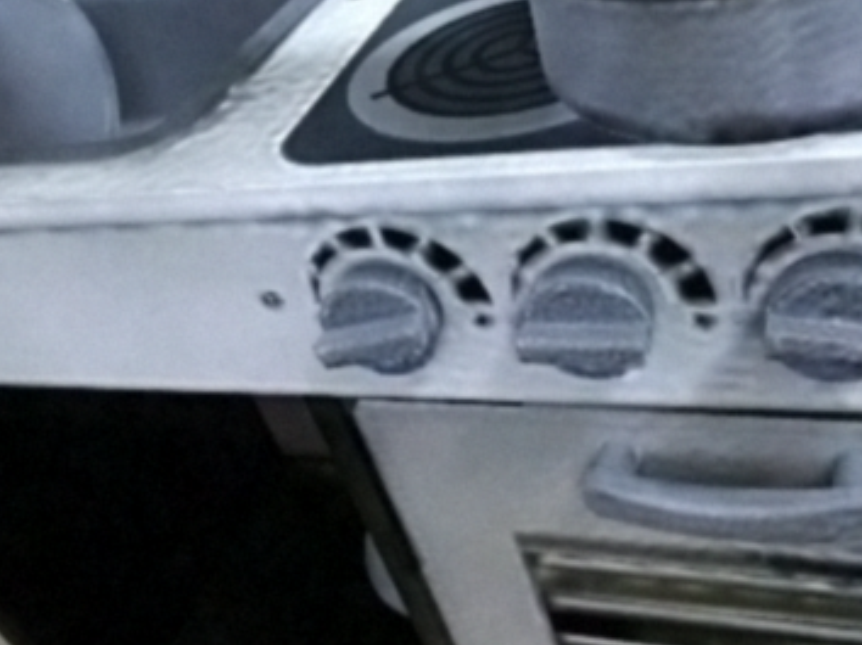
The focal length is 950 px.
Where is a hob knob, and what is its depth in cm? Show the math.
Location: (568, 307)
Edge pixels: (526, 302), (652, 334)
Size in pixels = sqrt((652 - 526)**2 + (334 - 302)**2) = 130 px
Actual size ~ 3.8 cm
Distance from the camera = focal length * actual size / size in pixels = 950 * 3.8 / 130 = 27.8 cm
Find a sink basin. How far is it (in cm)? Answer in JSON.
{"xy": [188, 18], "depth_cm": 46.7}
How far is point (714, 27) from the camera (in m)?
0.21
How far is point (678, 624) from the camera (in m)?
0.42
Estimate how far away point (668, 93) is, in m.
0.23
